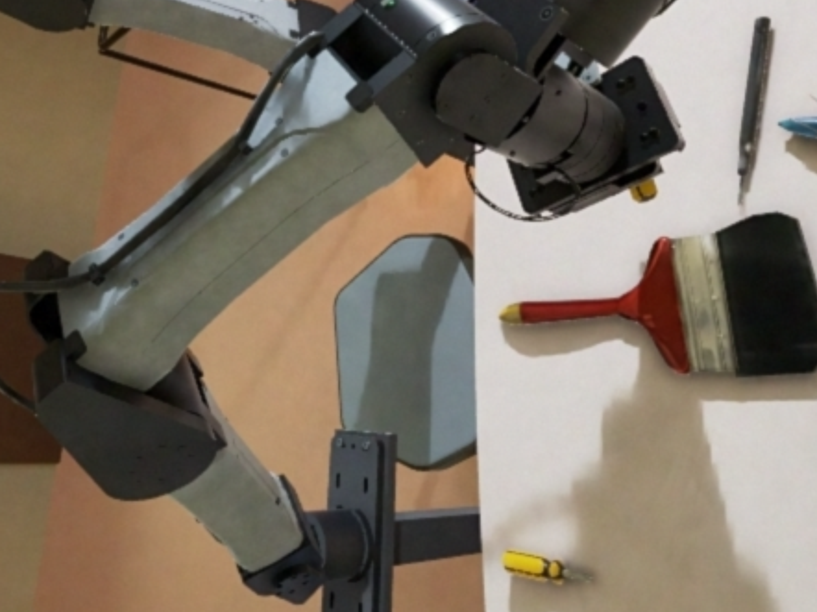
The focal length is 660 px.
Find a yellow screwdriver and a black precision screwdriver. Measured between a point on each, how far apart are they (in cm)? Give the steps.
Yellow screwdriver: at (559, 574), depth ≈ 49.7 cm
Black precision screwdriver: at (760, 36), depth ≈ 47.8 cm
Difference in the image plane ≈ 42.5 cm
Depth difference = 49.7 - 47.8 = 1.9 cm
Total distance = √(difference in the image plane² + depth difference²) = √(42.5² + 1.9²) = 42.5 cm
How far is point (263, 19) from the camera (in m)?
0.644
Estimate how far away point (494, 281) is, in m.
0.614
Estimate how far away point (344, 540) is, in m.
0.607
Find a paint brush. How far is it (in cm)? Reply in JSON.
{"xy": [740, 328], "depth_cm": 44.5}
